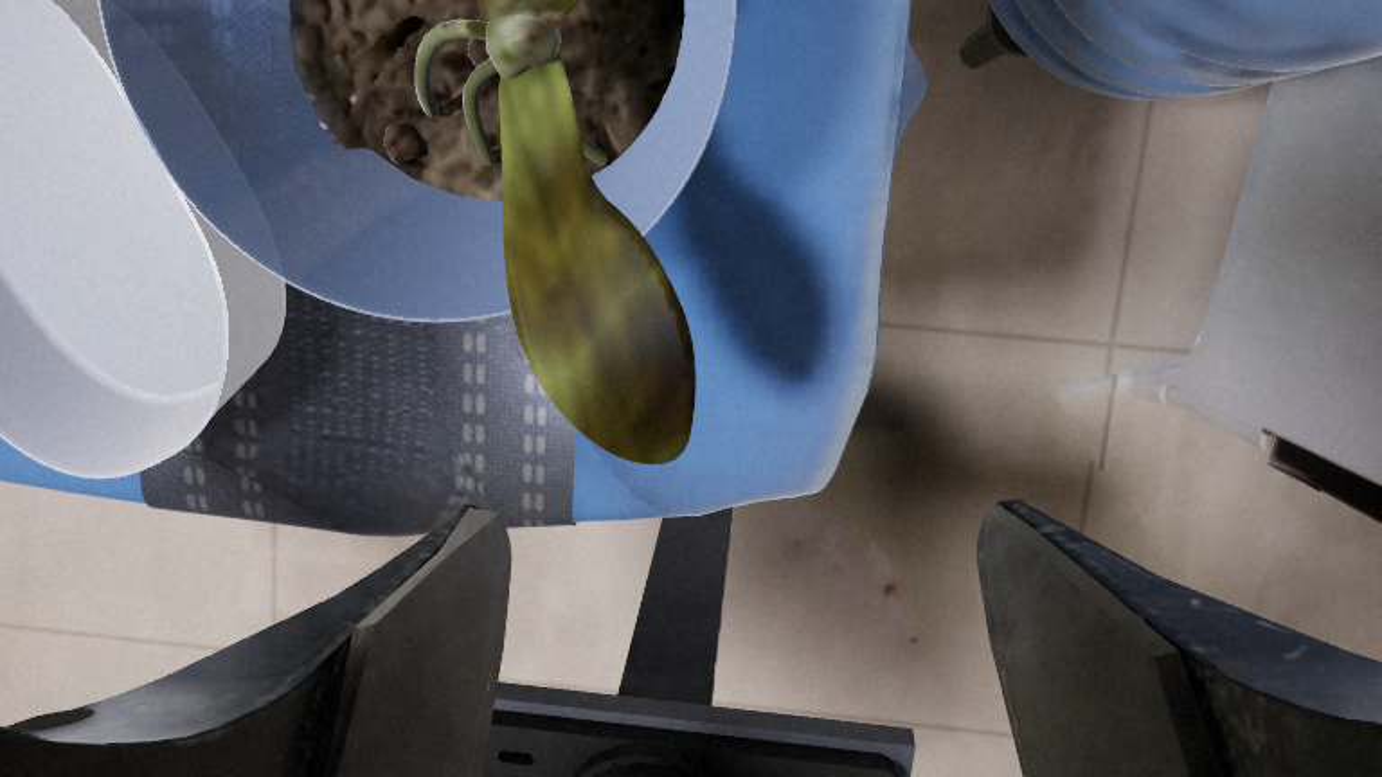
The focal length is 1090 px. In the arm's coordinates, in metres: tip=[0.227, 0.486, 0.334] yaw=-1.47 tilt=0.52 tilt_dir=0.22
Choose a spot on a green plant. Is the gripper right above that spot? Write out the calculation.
Green plant: pixel (600, 322)
Spot straight below the gripper: (768, 205)
Gap right in the image ≈ -0.044 m
Gap up in the image ≈ -0.016 m
Image right, in the arm's axes = (cos(yaw), sin(yaw)) = (cos(-1.47), sin(-1.47)) = (0.101, -0.995)
Image up, in the arm's axes = (-sin(yaw), cos(yaw)) = (0.995, 0.101)
Move = gap right × image right + gap up × image up = -0.044 × (0.101, -0.995) + (-0.016) × (0.995, 0.101) = (-0.020, 0.042) m
Target = tip + move = (0.227, 0.486) + (-0.020, 0.042) = (0.207, 0.528) m
Distance to move = √((-0.020)² + 0.042²) = 0.047 m
Lined up (within 0.02 m)? 0.047 ≥ 0.02, so no
